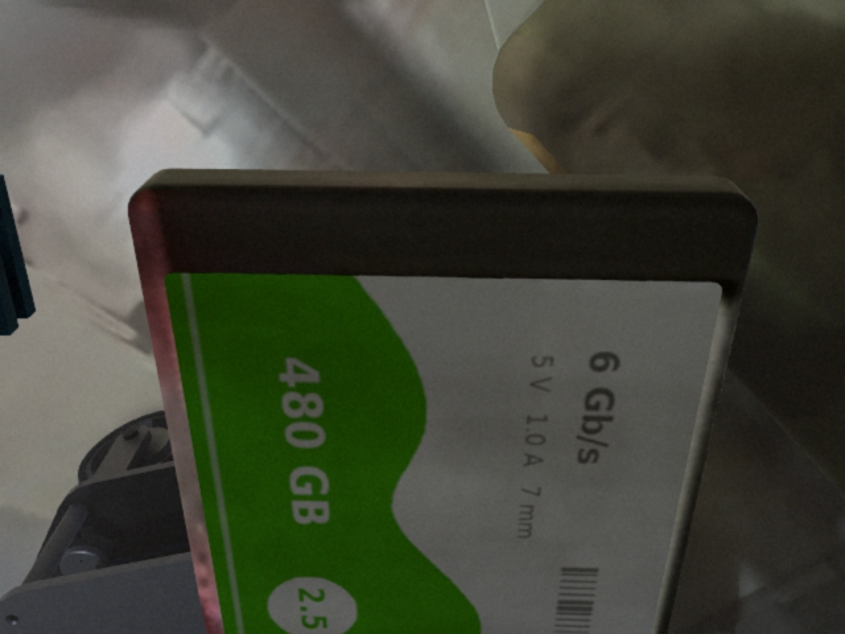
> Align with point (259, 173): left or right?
Left
